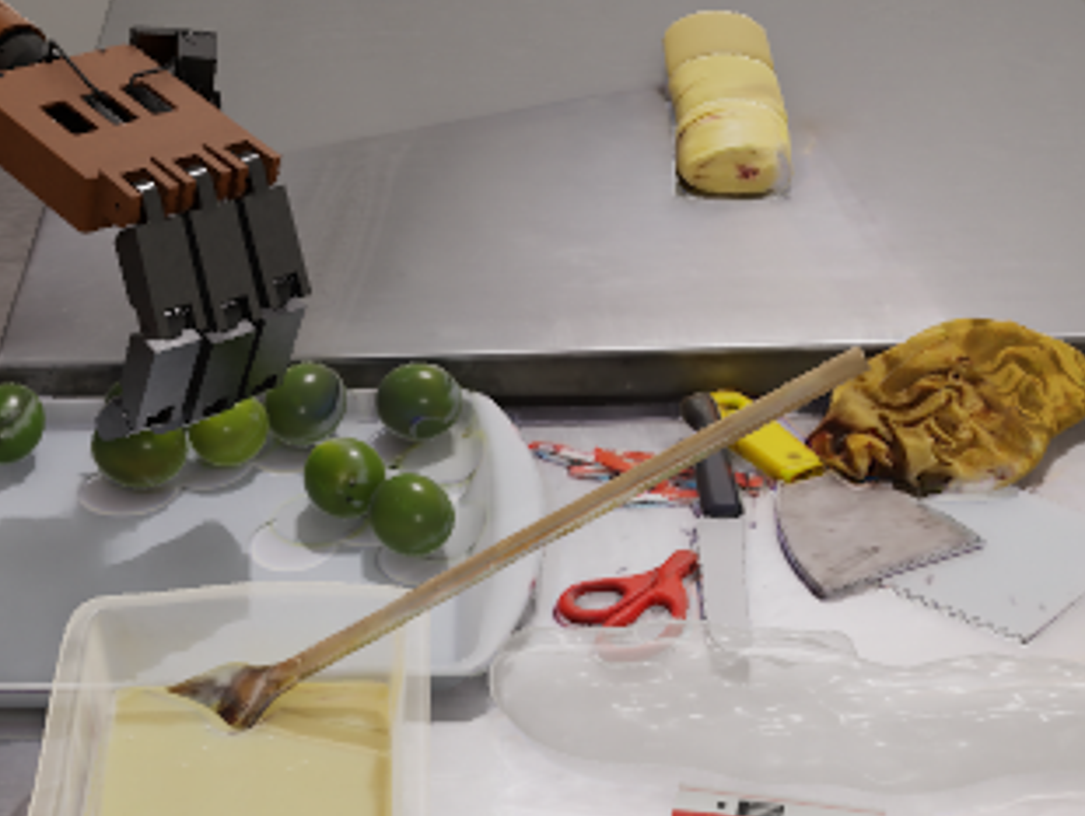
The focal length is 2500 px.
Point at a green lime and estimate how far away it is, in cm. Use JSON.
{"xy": [393, 516], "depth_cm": 143.9}
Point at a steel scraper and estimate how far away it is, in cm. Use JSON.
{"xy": [827, 520], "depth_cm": 146.8}
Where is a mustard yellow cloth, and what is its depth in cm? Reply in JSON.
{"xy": [953, 439], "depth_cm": 150.3}
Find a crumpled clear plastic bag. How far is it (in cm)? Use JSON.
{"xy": [995, 712], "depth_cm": 125.7}
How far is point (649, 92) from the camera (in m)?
1.94
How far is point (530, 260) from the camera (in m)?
1.70
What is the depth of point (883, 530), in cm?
145.5
